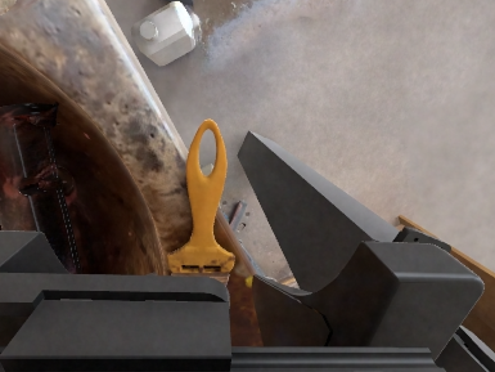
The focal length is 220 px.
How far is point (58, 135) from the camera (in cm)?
46.6
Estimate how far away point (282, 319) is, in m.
0.094
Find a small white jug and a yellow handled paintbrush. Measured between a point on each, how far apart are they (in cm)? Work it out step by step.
Small white jug: at (169, 26), depth: about 71.0 cm
Yellow handled paintbrush: at (189, 254), depth: about 24.5 cm
Offset across the image: about 55.3 cm
Depth offset = 71.0 - 24.5 = 46.5 cm
Straight-line distance = sqrt(offset across the image^2 + depth offset^2) = sqrt(55.3^2 + 46.5^2) = 72.3 cm
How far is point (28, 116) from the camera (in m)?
0.342
